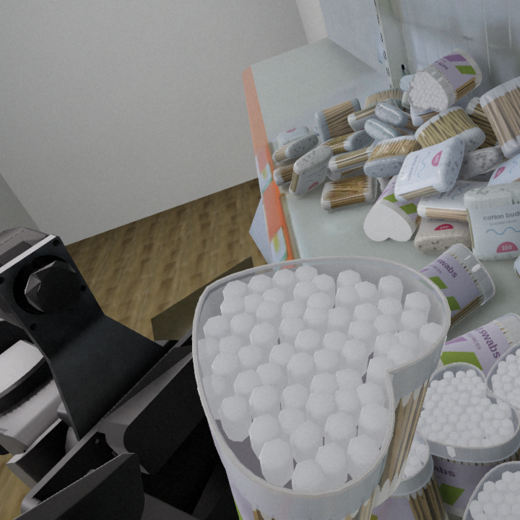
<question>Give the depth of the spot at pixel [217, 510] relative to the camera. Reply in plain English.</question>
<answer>In this image, the depth of the spot at pixel [217, 510] is roughly 0.190 m.</answer>
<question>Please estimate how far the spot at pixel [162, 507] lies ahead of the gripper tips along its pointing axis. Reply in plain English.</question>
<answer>The axial distance from the jaws to the spot at pixel [162, 507] is 0.026 m.</answer>
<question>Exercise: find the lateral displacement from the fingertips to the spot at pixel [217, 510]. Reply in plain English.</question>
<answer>Taken left-right from the claw, the spot at pixel [217, 510] is located 0.046 m to the left.</answer>
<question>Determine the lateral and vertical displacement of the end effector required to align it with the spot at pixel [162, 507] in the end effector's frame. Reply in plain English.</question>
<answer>To face the spot at pixel [162, 507] head-on, the hand should translate 0.049 m to the left and 0.036 m down.</answer>
